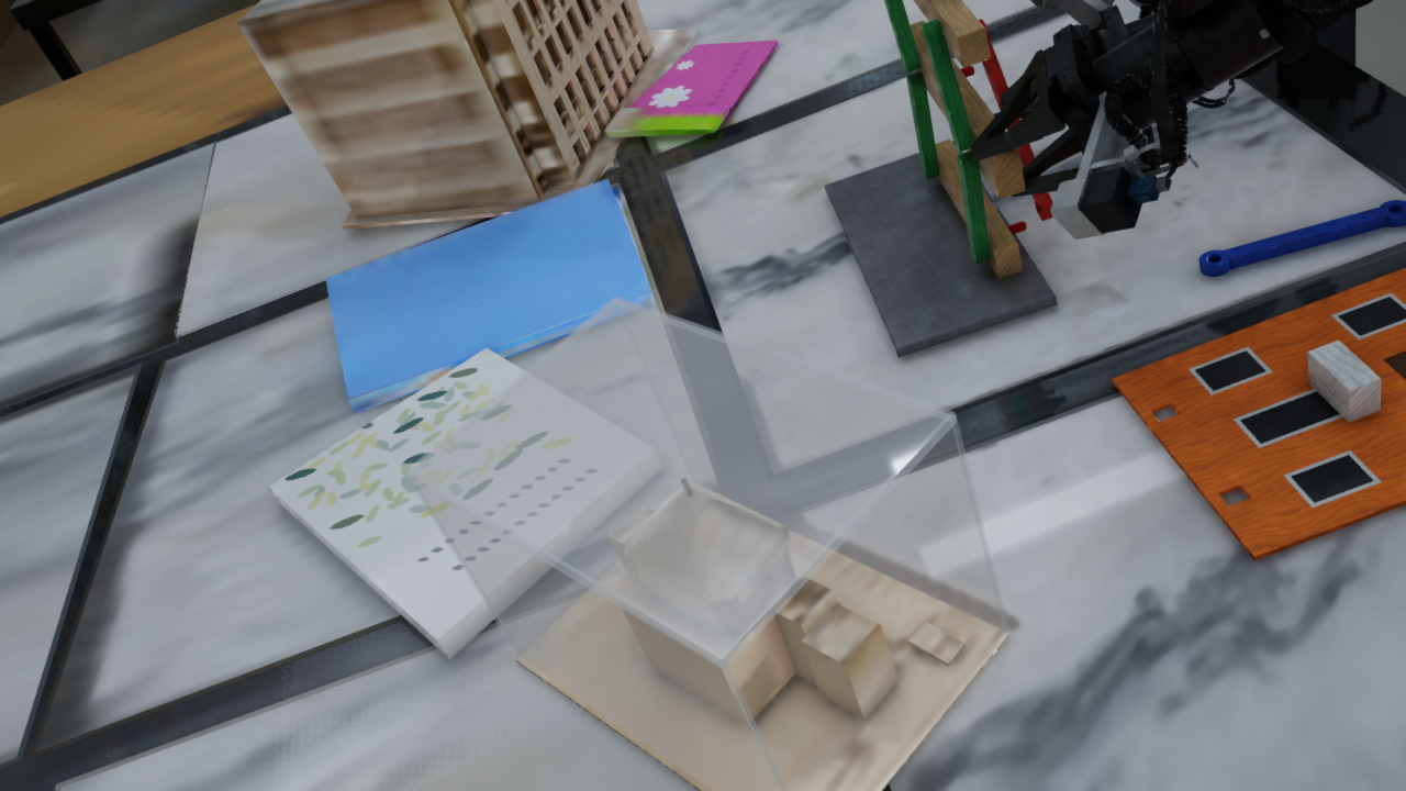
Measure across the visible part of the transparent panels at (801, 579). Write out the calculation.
Real size ~ 32.9 cm
Endpoints: (513, 380), (960, 689)
Apparent size = sqrt((960 - 513)**2 + (689 - 380)**2) = 543 px
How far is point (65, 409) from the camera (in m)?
1.381
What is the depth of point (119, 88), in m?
2.384
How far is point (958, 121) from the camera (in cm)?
93.3
